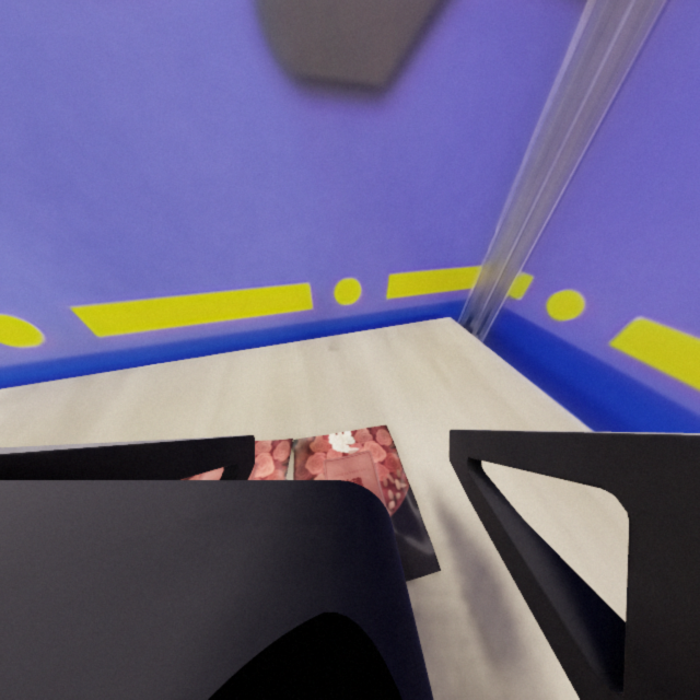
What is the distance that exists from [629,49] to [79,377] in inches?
22.57

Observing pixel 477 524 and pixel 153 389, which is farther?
pixel 153 389

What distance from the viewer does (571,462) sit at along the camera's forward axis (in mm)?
45

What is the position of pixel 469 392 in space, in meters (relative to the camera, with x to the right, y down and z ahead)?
(0.123, 0.043, 0.218)

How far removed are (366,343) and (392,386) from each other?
0.246ft

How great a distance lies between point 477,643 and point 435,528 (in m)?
0.043

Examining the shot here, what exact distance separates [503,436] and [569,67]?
1.073 feet

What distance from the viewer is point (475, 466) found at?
0.081m

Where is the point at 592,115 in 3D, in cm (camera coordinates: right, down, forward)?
(21.3, -20.6, 18.5)

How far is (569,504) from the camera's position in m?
0.144

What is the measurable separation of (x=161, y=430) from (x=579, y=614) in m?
0.252

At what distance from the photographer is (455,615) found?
107 millimetres

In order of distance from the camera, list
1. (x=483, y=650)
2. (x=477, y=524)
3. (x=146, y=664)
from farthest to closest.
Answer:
(x=477, y=524) > (x=483, y=650) > (x=146, y=664)

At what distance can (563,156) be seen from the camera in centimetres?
20.1

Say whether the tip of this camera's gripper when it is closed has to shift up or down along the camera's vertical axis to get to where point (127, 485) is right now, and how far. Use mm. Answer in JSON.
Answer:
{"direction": "up", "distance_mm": 31}

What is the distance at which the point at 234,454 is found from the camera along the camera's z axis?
0.263 ft

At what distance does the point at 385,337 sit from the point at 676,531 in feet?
0.857

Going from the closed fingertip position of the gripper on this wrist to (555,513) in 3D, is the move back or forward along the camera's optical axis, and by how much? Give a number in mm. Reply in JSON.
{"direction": "forward", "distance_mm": 44}

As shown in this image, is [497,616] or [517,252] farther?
[517,252]

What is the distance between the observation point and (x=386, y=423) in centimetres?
18.9

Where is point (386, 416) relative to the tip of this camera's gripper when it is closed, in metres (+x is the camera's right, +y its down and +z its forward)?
(0.033, 0.017, 0.098)

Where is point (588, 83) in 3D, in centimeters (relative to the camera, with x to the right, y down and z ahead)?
(19.5, -21.8, 17.3)

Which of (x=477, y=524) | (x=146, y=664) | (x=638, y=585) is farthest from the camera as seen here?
(x=477, y=524)

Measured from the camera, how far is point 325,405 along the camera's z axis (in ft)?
0.667

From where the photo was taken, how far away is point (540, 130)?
0.681 ft

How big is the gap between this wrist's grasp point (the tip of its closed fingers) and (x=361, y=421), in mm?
96

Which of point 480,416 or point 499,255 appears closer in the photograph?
point 480,416
